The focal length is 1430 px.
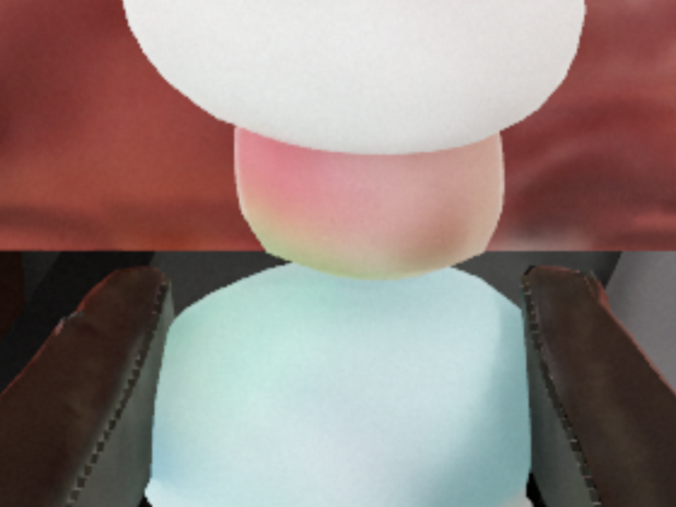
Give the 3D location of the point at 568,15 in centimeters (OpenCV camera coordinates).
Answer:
(1.4, -1.4, 8.5)

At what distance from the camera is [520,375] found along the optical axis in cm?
9.3

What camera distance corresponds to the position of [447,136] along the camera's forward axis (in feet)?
0.271

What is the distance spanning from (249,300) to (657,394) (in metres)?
0.028

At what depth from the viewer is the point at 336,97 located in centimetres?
7.9

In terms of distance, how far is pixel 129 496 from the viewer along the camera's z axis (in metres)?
0.085

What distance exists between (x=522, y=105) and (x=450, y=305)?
1.6 cm

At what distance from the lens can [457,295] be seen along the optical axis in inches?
3.78

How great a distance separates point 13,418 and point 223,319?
0.060 ft

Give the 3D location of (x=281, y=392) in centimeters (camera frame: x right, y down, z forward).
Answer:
(-0.3, 0.8, 8.7)

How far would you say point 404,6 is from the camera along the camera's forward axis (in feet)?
0.255

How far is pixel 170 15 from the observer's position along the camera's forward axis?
0.268 feet

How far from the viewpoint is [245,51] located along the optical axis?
0.079 metres

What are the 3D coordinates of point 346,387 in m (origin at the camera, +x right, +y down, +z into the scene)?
(0.001, 0.008, 0.087)

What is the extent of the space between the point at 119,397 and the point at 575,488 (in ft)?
0.086

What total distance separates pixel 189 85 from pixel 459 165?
0.69 inches

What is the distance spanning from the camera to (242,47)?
3.11 inches
